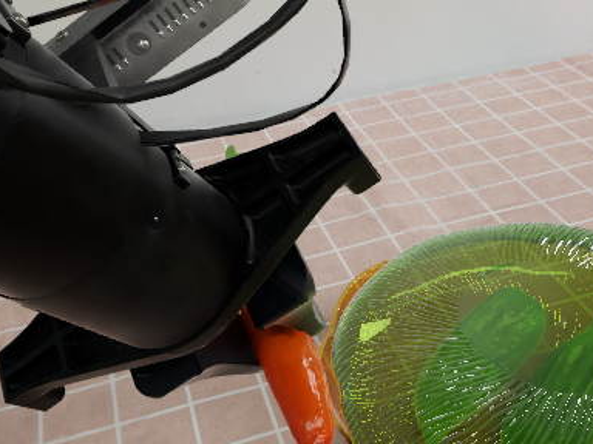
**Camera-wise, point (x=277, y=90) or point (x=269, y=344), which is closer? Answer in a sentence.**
Point (x=269, y=344) is closer to the camera.

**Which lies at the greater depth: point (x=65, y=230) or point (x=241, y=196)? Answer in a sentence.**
My answer is point (x=241, y=196).

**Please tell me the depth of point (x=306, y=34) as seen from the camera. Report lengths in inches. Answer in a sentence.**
The camera is 29.4 in from point (x=306, y=34).

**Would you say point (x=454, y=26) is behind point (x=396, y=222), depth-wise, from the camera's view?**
yes

